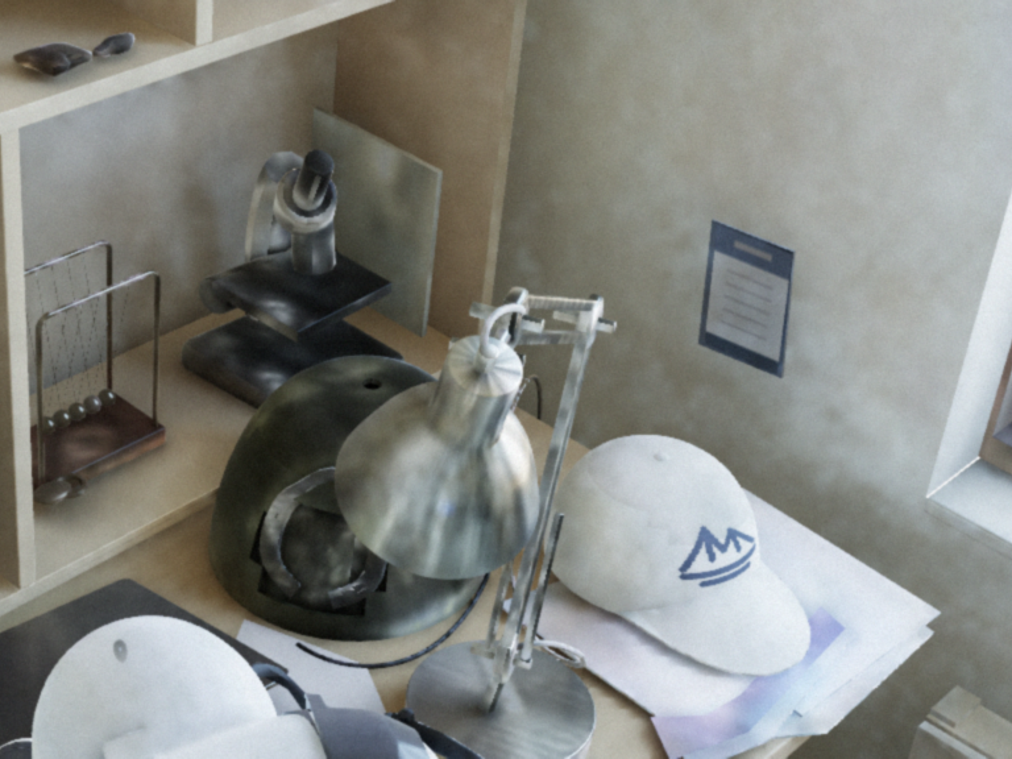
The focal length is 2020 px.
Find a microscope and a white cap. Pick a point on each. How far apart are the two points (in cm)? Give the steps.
Microscope: at (261, 345), depth ≈ 208.9 cm
White cap: at (666, 568), depth ≈ 182.0 cm
Offset in the image plane ≈ 44.5 cm
Depth offset = 208.9 − 182.0 = 26.9 cm
Straight-line distance = √(offset in the image plane² + depth offset²) = √(44.5² + 26.9²) = 52.0 cm
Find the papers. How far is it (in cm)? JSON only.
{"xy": [874, 604], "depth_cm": 190.9}
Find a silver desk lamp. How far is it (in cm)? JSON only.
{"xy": [449, 515], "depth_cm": 133.6}
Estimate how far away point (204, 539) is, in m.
1.896
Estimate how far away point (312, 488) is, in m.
1.783
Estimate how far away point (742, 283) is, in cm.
209.5
